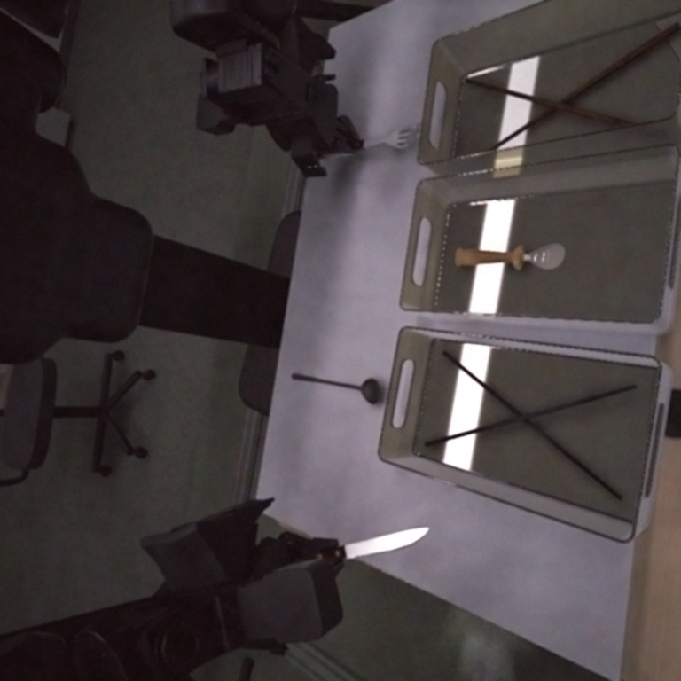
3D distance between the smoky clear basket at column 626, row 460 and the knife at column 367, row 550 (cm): 27.0
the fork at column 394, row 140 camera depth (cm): 68.8
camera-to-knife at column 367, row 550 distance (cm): 52.7
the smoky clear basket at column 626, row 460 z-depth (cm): 47.5
